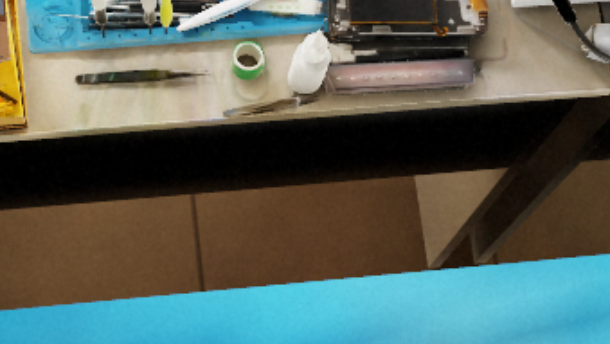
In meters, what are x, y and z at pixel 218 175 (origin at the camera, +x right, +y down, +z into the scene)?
(-0.096, 0.004, 1.575)

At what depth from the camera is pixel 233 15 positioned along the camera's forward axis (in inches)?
55.78

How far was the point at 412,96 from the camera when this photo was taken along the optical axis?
4.654 feet

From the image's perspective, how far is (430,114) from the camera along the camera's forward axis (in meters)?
1.464

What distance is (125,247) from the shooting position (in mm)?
2108

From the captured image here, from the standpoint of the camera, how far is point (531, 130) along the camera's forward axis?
5.111ft

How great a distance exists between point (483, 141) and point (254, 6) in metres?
0.319

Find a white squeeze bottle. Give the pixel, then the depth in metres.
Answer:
(303,74), 1.359 metres

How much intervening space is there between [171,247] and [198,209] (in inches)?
2.83

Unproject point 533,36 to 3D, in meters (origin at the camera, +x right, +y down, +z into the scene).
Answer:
(0.234, -0.138, 1.454)

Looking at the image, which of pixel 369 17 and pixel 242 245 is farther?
pixel 242 245

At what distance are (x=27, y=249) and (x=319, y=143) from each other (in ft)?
2.410

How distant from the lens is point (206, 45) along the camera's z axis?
4.626 feet

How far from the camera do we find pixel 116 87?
138.6 cm

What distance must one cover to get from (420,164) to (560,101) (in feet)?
0.700

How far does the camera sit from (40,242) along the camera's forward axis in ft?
6.878

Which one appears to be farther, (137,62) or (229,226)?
(229,226)

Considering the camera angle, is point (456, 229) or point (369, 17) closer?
point (369, 17)
